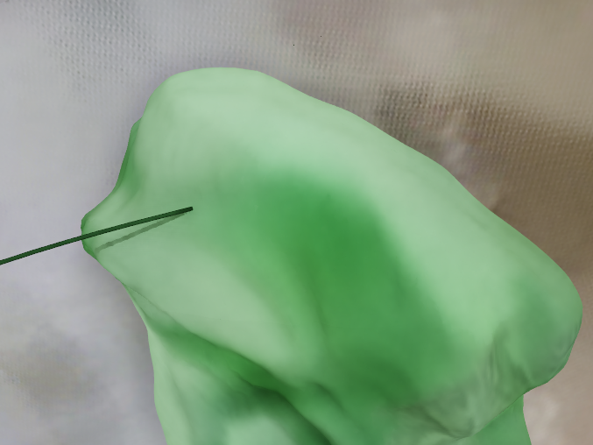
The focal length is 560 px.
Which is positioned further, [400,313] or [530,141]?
[530,141]

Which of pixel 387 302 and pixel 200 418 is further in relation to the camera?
pixel 200 418

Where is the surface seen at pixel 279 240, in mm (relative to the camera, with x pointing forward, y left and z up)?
(118, 4, -4)

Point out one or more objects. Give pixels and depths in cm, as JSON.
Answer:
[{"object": "green cloth", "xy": [413, 301], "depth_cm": 11.4}]

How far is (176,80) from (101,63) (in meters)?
0.042

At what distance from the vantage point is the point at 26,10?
0.156m

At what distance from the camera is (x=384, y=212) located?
4.52 inches

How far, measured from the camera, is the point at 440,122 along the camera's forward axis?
6.88 inches

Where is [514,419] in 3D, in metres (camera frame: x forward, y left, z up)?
(0.144, -0.056, -0.050)

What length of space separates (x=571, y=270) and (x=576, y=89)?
65 mm

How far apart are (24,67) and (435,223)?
0.413 ft

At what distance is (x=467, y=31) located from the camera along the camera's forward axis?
0.164 m

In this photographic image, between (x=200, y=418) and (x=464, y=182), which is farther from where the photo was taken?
(x=464, y=182)

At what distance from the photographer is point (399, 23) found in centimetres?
16.2

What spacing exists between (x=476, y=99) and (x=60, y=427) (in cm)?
19.5

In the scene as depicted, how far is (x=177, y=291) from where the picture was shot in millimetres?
132

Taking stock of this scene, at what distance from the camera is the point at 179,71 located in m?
0.165

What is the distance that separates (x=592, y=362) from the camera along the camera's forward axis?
218 millimetres
